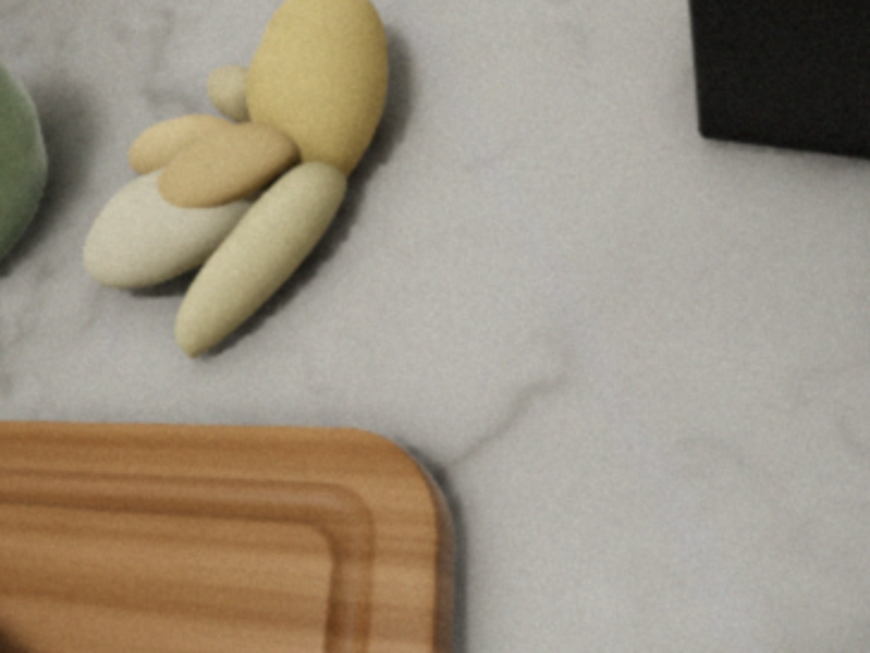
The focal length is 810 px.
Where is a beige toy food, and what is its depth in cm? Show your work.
Position in the image: (304, 120)
Endpoints: (139, 286), (382, 25)
Apparent span = sqrt((382 - 139)^2 + (286 - 25)^2) = 357 px
Real span ≈ 10.6 cm
Depth = focal length * real span / apparent span = 810 * 10.6 / 357 = 24.1 cm
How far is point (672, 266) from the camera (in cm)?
20.1
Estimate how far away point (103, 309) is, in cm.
25.8
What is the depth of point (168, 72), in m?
0.317
